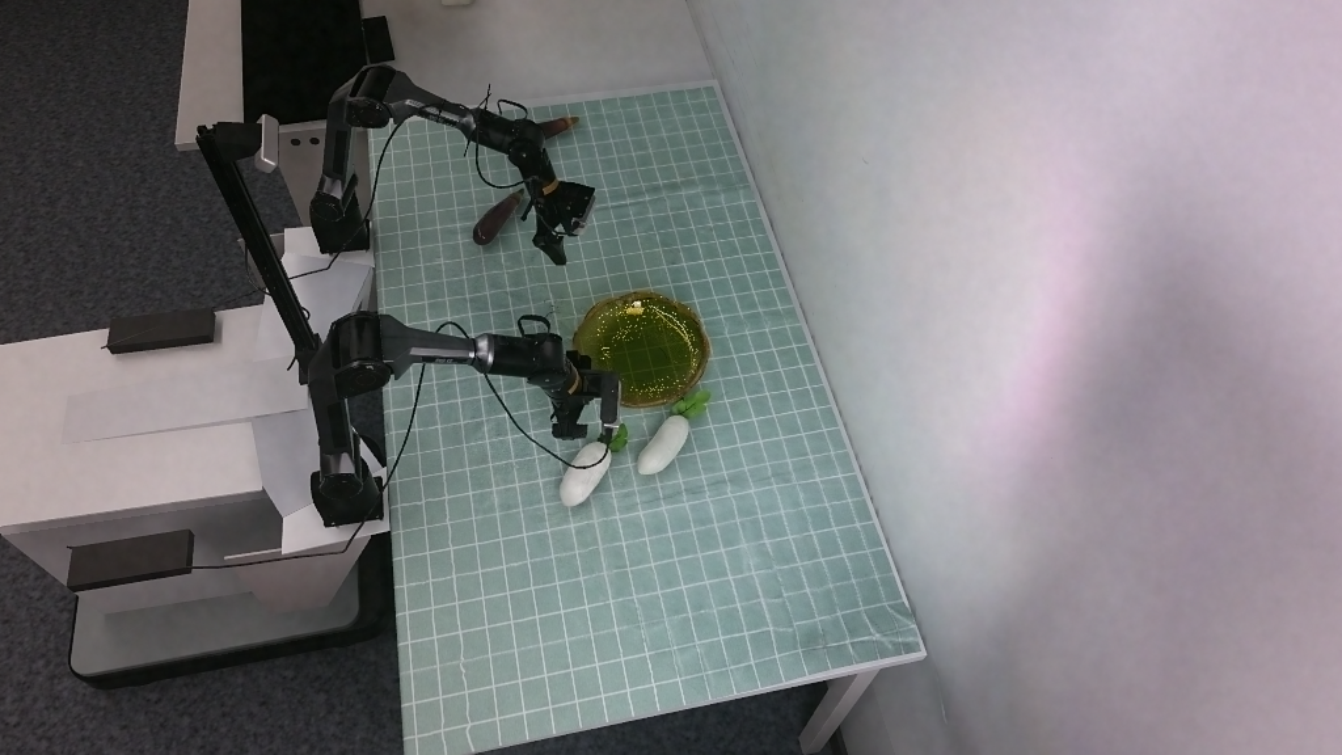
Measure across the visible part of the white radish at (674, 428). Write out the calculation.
True size ≈ 18.0 cm
Edges: (644, 474), (701, 390)
Size in the image = sqrt((701 - 644)^2 + (474 - 390)^2) = 102 px
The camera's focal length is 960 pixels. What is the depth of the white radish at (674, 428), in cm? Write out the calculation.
Depth = focal length * true size / size in the image = 960 * 18.0 / 102 = 169.4 cm
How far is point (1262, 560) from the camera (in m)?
0.772
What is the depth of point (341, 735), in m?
2.098
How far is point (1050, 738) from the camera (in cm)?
116.3
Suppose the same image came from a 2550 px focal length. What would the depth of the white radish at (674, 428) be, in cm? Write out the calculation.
Depth = focal length * true size / size in the image = 2550 * 18.0 / 102 = 450.0 cm
